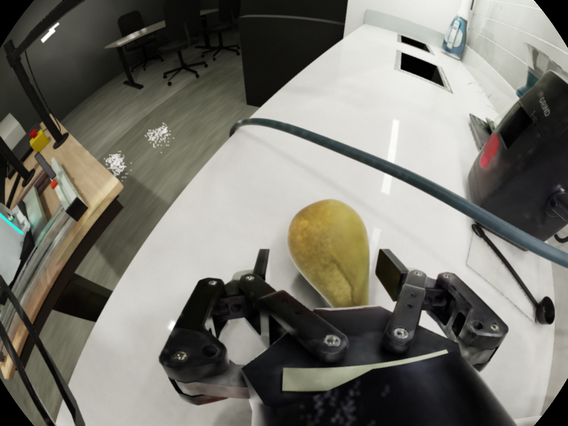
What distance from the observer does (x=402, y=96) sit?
1.287 ft

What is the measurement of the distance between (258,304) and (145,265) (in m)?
0.17

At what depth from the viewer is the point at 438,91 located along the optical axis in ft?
1.45

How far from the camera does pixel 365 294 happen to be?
0.512 ft

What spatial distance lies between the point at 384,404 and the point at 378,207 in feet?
0.76

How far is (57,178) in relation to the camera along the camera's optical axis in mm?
343

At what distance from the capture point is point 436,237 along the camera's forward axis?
217 millimetres

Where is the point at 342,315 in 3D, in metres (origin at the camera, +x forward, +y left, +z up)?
(0.087, -0.025, -0.044)

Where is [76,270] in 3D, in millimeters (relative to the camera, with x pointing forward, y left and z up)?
(1010, 1359, -380)

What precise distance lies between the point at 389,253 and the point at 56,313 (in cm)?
182.6

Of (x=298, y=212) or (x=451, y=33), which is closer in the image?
(x=298, y=212)

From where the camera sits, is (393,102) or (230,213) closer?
(230,213)

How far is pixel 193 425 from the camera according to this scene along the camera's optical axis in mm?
119

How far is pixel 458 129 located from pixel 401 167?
1.257ft

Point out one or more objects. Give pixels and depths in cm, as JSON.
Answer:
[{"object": "black coffee scoop", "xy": [482, 234], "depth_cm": 20.9}]

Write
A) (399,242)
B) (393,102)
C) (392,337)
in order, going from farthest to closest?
(393,102)
(399,242)
(392,337)

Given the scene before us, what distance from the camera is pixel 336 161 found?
0.905 ft

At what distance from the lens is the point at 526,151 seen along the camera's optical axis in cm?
12.8
